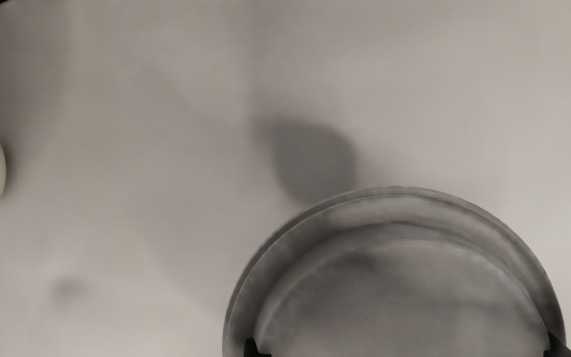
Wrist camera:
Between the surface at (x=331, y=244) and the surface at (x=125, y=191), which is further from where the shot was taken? I'd go with the surface at (x=125, y=191).
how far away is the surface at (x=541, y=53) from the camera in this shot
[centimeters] 24.8 cm or so.
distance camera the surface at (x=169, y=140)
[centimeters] The camera is 24.7 cm from the surface at (x=169, y=140).
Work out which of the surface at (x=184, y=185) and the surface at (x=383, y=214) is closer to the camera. The surface at (x=383, y=214) is closer to the camera.
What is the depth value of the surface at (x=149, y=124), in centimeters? Depth: 24.5 cm.
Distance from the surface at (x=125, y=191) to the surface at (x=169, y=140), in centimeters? Close to 2.9 cm.
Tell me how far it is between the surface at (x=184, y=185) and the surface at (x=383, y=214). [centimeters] approx 12.0 cm
